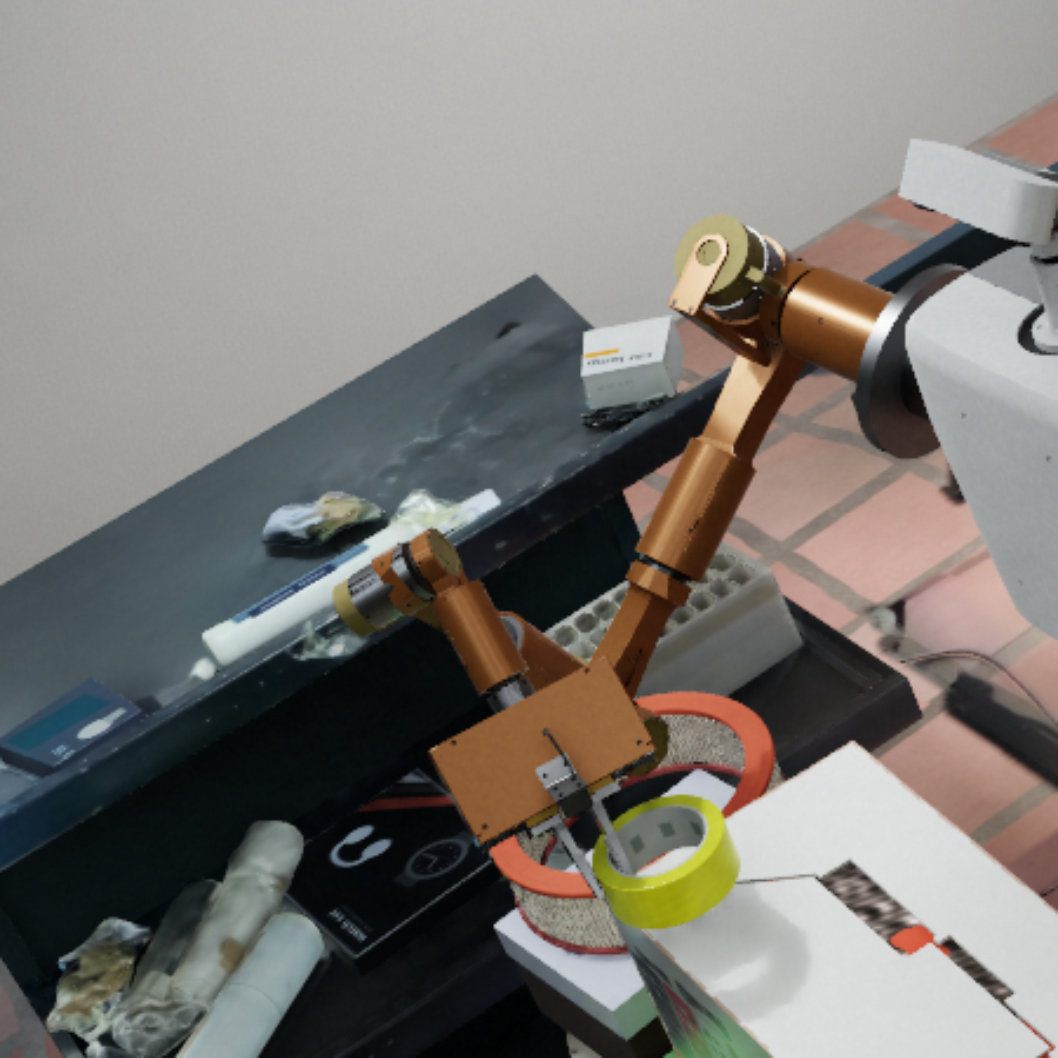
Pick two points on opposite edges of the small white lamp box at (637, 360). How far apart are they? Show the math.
Physical size ≈ 10.9 cm
Opposite edges: (580, 371), (683, 353)
Size in pixels = √((683 - 580)² + (371 - 353)²) = 105 px
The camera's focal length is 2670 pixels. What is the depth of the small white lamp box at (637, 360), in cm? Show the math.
Depth = focal length · physical size / size in pixels = 2670 · 10.9 / 105 = 277.2 cm
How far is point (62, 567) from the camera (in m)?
2.806
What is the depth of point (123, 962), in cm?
284.3
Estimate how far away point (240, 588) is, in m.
2.640
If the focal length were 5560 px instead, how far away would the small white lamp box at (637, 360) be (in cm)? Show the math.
Depth = focal length · physical size / size in pixels = 5560 · 10.9 / 105 = 577.2 cm
